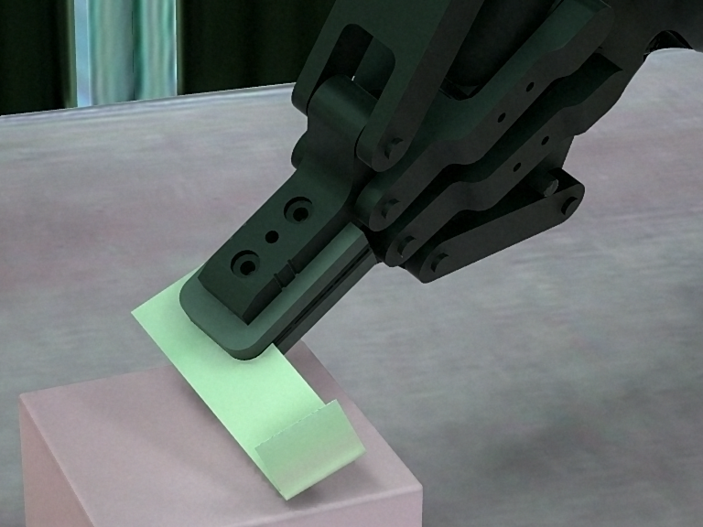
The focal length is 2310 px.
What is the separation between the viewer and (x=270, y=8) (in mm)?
1193

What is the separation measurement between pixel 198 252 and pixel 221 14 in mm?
484

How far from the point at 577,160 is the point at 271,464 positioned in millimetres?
349

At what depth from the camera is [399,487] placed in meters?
0.482

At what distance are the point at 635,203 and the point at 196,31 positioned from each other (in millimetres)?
481

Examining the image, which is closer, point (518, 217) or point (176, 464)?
point (176, 464)

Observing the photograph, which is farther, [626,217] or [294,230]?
[626,217]

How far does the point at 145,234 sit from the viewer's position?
737 millimetres

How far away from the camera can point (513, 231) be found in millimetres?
537

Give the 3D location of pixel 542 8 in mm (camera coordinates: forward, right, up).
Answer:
(484, 40, 53)

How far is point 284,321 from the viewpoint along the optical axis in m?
0.484

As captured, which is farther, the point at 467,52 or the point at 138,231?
the point at 138,231

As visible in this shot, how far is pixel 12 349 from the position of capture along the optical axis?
2.199 ft

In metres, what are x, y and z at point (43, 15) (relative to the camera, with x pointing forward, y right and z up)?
(1.175, -0.157, 0.126)

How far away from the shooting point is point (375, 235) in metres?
0.498

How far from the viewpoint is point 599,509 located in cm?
59.7

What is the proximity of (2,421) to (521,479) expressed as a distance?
143mm
